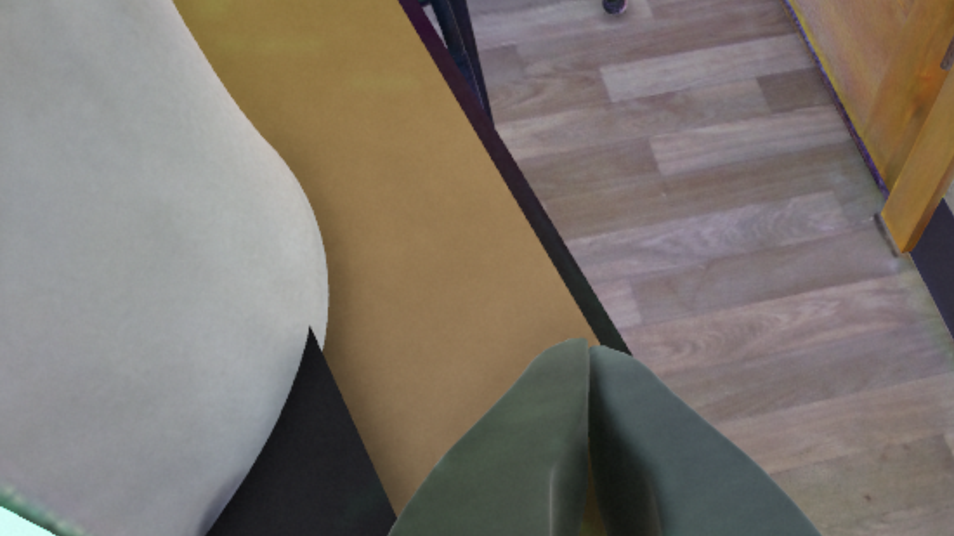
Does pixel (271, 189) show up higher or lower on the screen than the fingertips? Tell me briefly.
In the picture, pixel (271, 189) appears higher than the fingertips.
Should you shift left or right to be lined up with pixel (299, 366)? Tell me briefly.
Left for pixel (299, 366).
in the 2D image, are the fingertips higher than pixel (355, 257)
No.
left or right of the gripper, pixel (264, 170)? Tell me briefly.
Should be left.
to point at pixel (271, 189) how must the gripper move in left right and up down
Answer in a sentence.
Translate 0.059 metres to the left and 0.034 metres up.
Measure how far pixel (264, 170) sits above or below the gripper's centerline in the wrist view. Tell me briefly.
Roughly 0.037 metres up.
